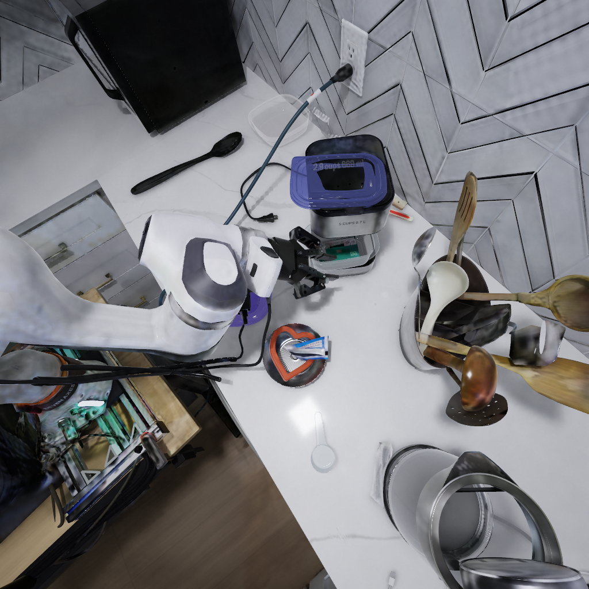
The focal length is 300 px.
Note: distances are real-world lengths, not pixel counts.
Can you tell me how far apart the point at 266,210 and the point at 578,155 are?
0.619 metres

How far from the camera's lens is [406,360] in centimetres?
63.2

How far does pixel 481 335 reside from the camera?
470mm

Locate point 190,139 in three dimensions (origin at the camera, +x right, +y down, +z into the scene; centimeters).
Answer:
(-33.1, -49.1, 95.4)

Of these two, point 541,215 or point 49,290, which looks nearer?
point 49,290

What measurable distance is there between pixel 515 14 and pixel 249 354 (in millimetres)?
685

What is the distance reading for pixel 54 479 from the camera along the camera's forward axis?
0.739 metres

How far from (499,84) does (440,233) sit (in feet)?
1.112

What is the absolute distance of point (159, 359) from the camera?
1067 mm

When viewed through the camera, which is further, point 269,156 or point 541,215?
point 269,156

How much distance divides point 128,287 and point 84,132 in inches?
24.78

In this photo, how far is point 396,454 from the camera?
55.3 centimetres

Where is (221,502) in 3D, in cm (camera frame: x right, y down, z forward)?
(-32.8, 93.8, 135.7)

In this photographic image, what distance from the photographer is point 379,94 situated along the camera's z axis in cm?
64.2

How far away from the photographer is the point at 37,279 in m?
0.294

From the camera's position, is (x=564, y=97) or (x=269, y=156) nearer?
(x=564, y=97)

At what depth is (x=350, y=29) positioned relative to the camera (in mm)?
598
